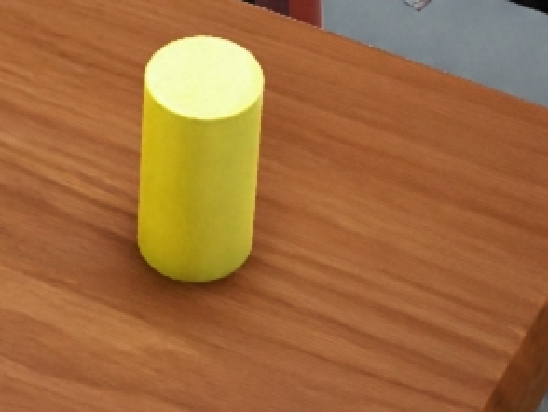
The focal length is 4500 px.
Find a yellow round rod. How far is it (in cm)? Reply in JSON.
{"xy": [191, 148], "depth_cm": 112.8}
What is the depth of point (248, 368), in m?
1.140
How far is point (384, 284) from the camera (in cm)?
116.1
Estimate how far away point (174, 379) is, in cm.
113.7
